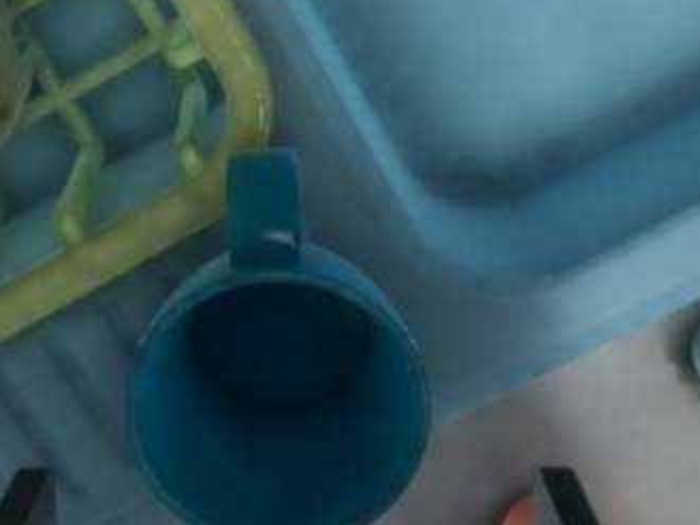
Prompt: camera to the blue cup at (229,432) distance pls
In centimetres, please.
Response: 26.9 centimetres

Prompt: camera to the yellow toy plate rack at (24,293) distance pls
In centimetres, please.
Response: 26.3 centimetres

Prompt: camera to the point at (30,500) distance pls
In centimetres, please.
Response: 19.1 centimetres

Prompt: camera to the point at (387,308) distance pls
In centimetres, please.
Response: 23.1 centimetres

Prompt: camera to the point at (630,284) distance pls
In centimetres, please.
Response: 27.8 centimetres

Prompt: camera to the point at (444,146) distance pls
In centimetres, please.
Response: 32.7 centimetres

